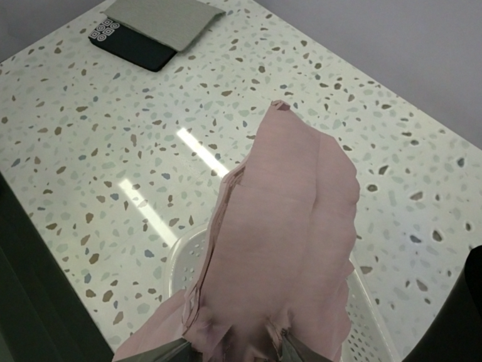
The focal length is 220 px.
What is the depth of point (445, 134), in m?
0.448
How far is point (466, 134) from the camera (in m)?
0.451
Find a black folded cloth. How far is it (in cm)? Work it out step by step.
Pixel: (150, 59)
Endpoints: (125, 60), (138, 32)
Apparent size = √((138 − 125)² + (60 − 32)²) = 31 px
Real size ≈ 7.8 cm
Distance = focal length × real size ÷ apparent size = 220 × 7.8 ÷ 31 = 55.4 cm
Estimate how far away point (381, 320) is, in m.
0.258
